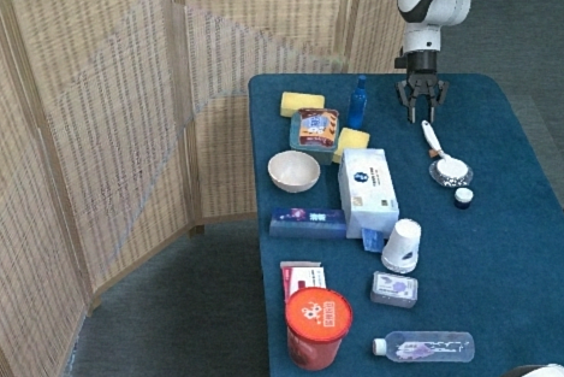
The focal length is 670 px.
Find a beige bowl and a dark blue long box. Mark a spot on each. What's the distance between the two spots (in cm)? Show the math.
Beige bowl: at (290, 172), depth ≈ 159.5 cm
Dark blue long box: at (280, 228), depth ≈ 145.0 cm
Difference across the image ≈ 14.1 cm
Depth difference = 159.5 − 145.0 = 14.5 cm
Straight-line distance = √(difference across the image² + depth difference²) = √(14.1² + 14.5²) = 20.2 cm
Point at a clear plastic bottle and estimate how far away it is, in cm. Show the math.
Position in the image: (439, 343)
Edges: (383, 346), (475, 346)
Apparent size = 475 − 383 = 92 px
Actual size ≈ 16.6 cm
Distance from the camera = focal length × actual size / apparent size = 670 × 16.6 / 92 = 120.9 cm
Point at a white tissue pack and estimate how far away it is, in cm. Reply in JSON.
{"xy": [362, 217], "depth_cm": 141.7}
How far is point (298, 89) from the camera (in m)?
1.84
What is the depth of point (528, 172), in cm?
163.5
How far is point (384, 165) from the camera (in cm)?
149.6
